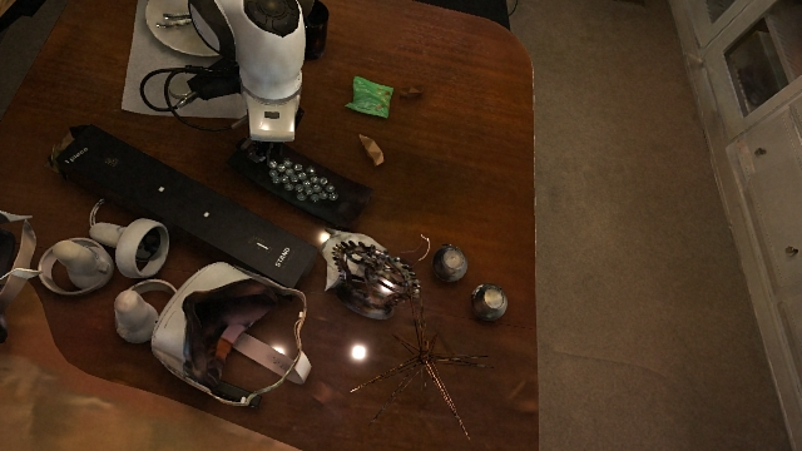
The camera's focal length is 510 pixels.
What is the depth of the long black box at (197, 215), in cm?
83.2
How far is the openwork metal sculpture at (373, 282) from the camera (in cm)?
81.4
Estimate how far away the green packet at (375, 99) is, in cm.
107.4
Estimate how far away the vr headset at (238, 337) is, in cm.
74.1
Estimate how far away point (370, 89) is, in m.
1.07
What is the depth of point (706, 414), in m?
1.82
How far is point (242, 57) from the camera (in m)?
0.67
